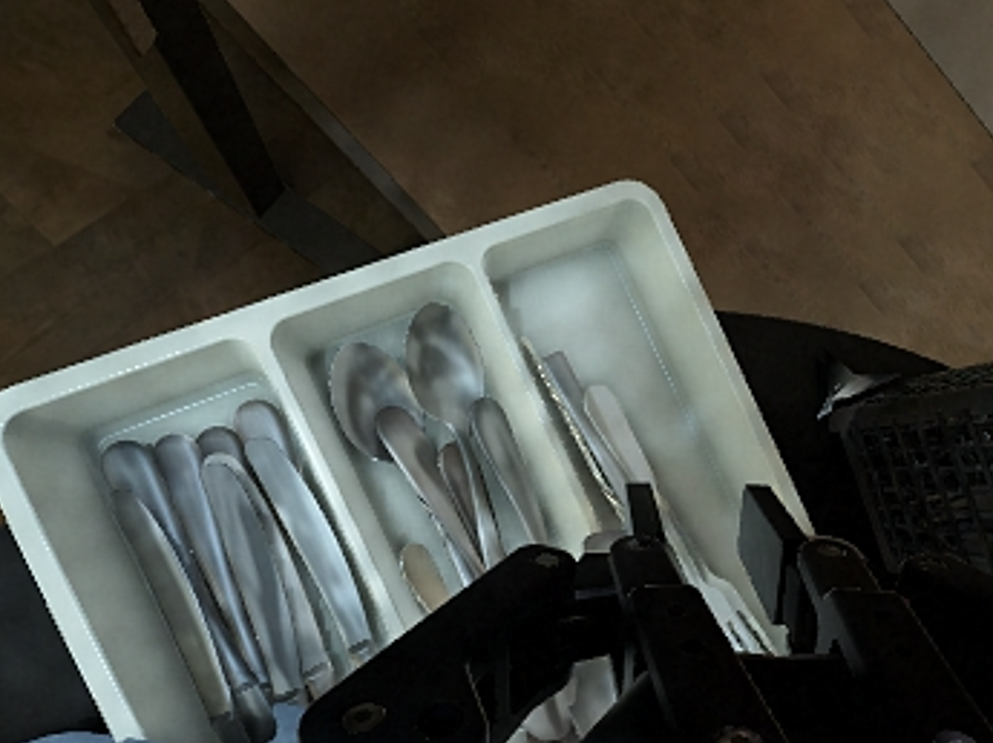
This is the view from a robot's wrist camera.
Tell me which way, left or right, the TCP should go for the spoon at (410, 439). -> left
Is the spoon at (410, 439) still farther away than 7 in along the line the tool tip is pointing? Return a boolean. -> false
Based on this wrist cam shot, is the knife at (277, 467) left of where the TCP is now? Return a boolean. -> true
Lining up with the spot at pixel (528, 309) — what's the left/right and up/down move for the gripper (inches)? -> 2.4 in to the left, 1.7 in up
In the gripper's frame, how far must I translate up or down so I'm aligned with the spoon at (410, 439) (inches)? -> 0.5 in down
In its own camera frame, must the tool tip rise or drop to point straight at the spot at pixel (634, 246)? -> up
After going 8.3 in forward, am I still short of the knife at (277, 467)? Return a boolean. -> false
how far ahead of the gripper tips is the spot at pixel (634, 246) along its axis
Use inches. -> about 6.7 in
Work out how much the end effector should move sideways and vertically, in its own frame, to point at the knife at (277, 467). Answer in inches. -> 6.6 in to the left, 0.8 in down
